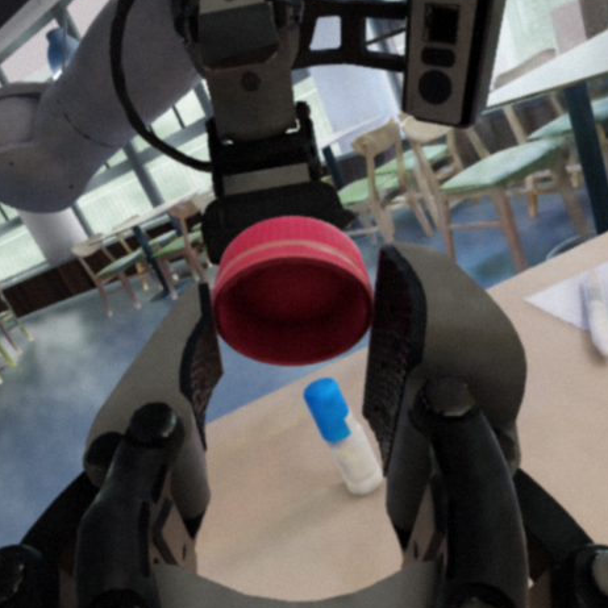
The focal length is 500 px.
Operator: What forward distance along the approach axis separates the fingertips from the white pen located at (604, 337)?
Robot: approximately 5.6 inches
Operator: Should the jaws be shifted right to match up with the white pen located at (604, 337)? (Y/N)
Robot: Y
